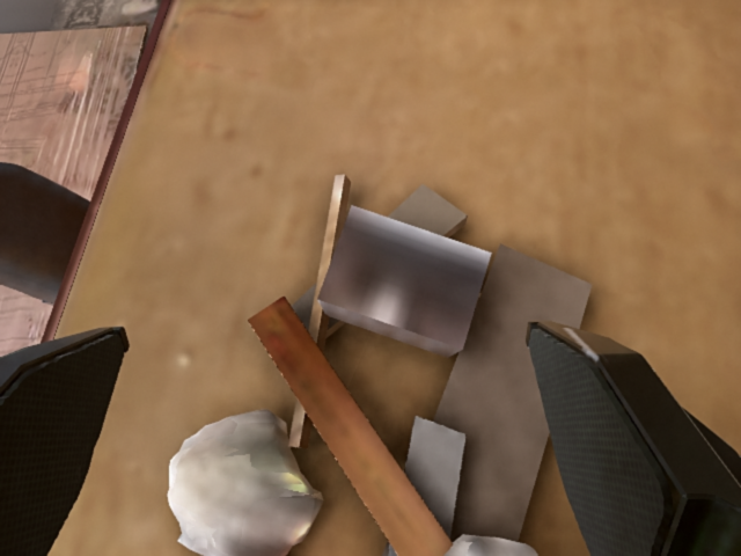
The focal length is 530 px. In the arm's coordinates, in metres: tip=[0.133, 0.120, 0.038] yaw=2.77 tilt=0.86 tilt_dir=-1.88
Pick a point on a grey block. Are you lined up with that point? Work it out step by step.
Grey block: at (379, 272)
Going straight down, the gripper lands at: (367, 403)
Gap right in the picture ~ 0.007 m
Gap up in the picture ~ 0.037 m
Picture right, in the arm's axes = (cos(yaw), sin(yaw)) = (cos(2.77), sin(2.77)) = (-0.932, 0.363)
Picture up, in the arm's axes = (-sin(yaw), cos(yaw)) = (-0.363, -0.932)
Move = gap right * picture right + gap up * picture up = 0.007 * (-0.932, 0.363) + 0.037 * (-0.363, -0.932) = (-0.020, -0.032) m
Target = tip + move = (0.133, 0.120) + (-0.020, -0.032) = (0.113, 0.088) m
Distance to move = sqrt((-0.020)**2 + (-0.032)**2) = 0.038 m
Lined up (within 0.02 m)? 0.038 >= 0.02, so no
